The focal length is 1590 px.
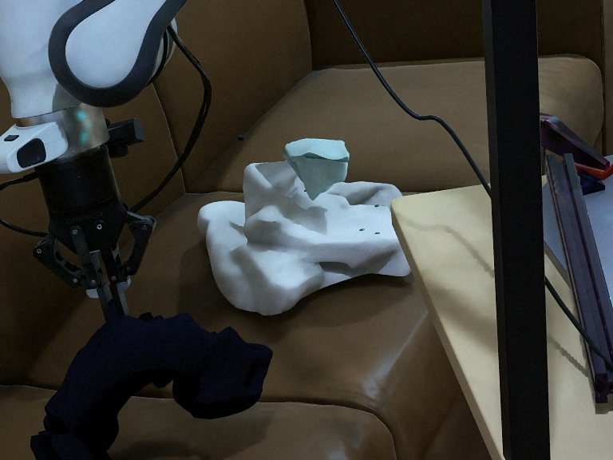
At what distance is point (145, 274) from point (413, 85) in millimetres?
727

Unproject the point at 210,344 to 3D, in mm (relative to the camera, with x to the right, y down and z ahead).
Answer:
(-98, 117, 1628)

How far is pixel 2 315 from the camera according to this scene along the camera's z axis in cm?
203.1

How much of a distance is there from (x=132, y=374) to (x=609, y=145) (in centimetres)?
150.7

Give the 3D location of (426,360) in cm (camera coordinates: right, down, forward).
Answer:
(14.6, 15.9, 193.7)

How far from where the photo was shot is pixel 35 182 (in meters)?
2.114

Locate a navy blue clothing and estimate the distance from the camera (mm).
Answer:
(74, 418), 1572 mm

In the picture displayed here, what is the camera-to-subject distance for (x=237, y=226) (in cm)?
215.0

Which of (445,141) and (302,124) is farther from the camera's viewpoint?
(302,124)

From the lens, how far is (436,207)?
59.02 inches

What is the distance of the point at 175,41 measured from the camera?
5.077ft

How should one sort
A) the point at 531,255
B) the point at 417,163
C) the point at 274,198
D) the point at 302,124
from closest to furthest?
the point at 531,255 → the point at 274,198 → the point at 417,163 → the point at 302,124

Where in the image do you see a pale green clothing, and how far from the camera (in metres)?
(327,156), 2.032 metres

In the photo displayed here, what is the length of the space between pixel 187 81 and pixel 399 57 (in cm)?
54.7

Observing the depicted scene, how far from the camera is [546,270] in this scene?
1363 millimetres

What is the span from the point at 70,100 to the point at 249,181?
0.586 meters

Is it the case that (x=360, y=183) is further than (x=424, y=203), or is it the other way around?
(x=360, y=183)

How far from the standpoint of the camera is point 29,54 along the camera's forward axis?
1542 millimetres

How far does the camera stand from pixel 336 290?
2048mm
